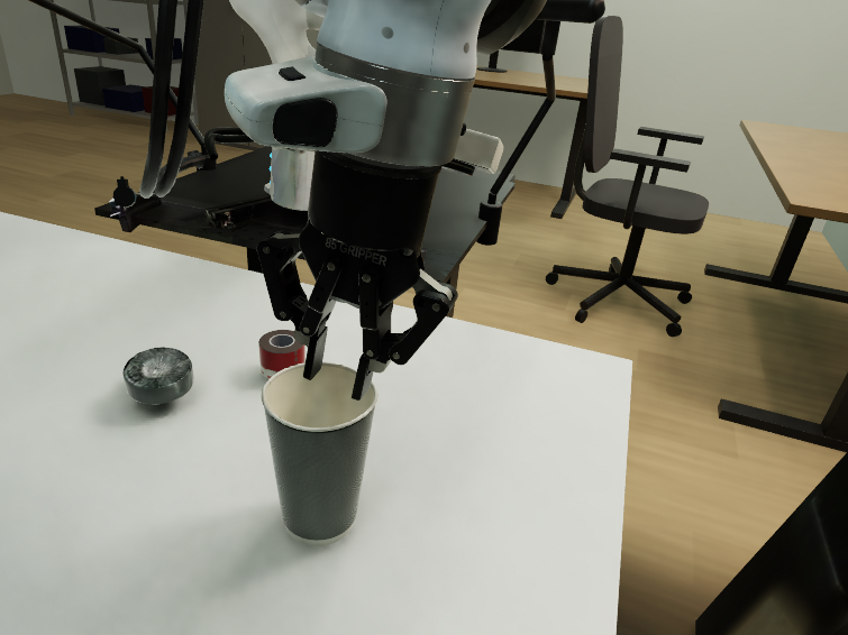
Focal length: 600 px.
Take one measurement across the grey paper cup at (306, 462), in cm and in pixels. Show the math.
Physical span ≈ 14.8 cm
Edge pixels: (293, 538), (325, 362)
Span in the image = √((325 - 293)² + (538 - 362)²) = 179 px
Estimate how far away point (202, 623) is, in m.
0.432
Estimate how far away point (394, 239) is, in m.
0.350
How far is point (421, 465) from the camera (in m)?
0.592
